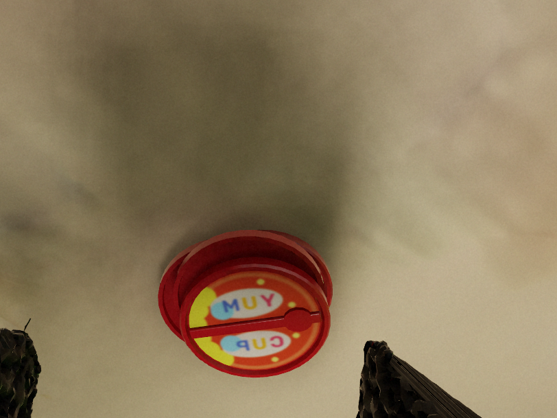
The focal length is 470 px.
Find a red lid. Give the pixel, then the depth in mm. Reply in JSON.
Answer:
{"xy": [237, 334], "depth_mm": 157}

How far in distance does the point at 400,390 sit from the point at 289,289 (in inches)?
2.82

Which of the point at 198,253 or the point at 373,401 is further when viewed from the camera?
the point at 198,253

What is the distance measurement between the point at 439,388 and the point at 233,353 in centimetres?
9.5

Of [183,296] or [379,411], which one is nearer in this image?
[379,411]

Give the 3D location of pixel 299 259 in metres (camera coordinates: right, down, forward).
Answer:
(0.006, 0.017, 0.150)

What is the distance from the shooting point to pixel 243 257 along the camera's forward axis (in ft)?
0.478

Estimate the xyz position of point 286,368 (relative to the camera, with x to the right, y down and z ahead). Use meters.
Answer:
(0.002, 0.057, 0.164)

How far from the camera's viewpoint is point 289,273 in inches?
5.69

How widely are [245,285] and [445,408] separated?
83 mm

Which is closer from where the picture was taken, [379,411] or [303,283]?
[379,411]

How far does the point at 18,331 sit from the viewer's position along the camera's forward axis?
86 millimetres

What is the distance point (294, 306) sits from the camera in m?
0.152

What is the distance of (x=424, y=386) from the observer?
8.0 cm

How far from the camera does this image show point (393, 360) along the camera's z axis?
90mm

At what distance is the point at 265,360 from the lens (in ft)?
0.536

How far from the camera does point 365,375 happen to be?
0.315ft
